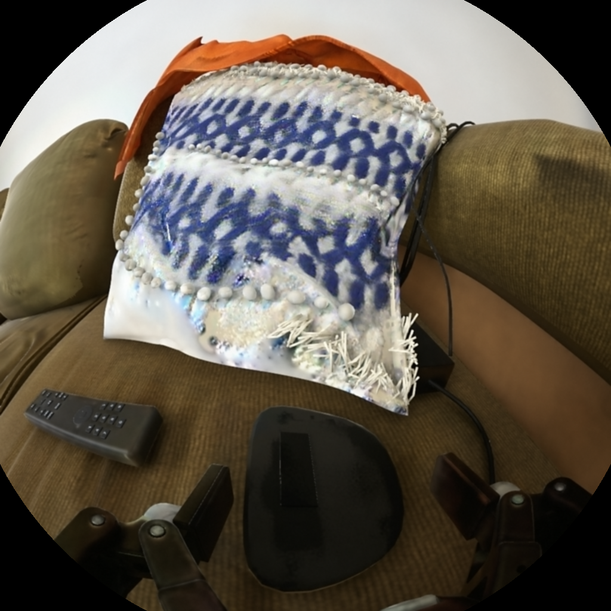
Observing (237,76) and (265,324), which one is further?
(237,76)

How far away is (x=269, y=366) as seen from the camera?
0.160m

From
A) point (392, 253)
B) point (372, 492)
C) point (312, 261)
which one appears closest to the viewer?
point (372, 492)

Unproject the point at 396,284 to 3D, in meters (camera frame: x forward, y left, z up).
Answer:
(0.180, -0.073, 0.017)

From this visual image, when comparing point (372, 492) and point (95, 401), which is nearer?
point (372, 492)

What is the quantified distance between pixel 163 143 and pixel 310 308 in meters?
0.294

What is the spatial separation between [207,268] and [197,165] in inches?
4.46

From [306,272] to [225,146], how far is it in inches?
7.23

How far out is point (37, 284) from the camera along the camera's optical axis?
24.8cm

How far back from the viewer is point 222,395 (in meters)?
0.173

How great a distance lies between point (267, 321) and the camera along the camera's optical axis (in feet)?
0.514

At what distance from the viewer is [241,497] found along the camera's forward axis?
0.318 ft

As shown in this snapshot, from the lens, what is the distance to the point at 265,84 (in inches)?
8.00

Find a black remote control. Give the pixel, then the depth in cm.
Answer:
(64,411), 10.8 cm

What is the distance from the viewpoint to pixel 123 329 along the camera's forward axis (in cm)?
21.8

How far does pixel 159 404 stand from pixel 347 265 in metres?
0.191

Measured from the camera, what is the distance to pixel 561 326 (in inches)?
4.20

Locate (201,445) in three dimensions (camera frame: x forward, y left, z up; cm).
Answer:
(12.8, 6.9, -9.3)
